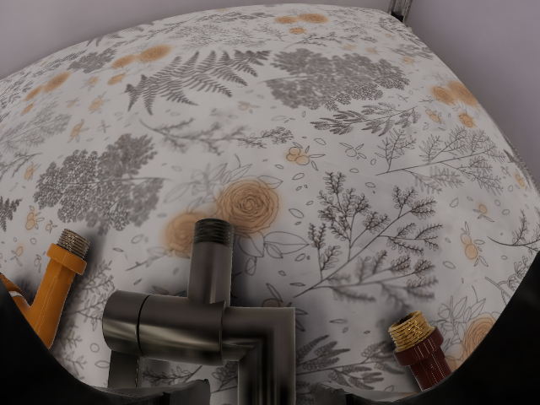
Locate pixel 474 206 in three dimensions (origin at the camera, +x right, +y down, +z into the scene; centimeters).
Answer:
(15.8, 0.3, 17.3)

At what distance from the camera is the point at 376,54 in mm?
273

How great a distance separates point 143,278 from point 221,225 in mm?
61

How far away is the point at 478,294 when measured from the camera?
0.456 ft

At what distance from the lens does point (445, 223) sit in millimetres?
166

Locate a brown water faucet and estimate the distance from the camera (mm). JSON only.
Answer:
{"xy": [420, 337], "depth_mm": 109}

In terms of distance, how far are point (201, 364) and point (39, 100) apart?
0.36 m

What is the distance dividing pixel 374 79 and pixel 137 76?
0.812 feet

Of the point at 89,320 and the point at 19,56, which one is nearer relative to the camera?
the point at 89,320

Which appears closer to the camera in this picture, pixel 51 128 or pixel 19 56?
pixel 51 128

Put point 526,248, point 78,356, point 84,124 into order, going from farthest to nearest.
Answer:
point 84,124 > point 526,248 > point 78,356

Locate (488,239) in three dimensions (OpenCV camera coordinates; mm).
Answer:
(163, 27, 159)

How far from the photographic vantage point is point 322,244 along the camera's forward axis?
0.524 feet

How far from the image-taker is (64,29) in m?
0.29

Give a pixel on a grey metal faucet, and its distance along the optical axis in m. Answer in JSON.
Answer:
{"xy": [175, 334], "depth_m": 0.104}

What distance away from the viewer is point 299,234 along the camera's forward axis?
0.535ft

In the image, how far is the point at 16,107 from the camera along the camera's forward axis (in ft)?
0.81

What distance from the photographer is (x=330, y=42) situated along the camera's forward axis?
282 millimetres
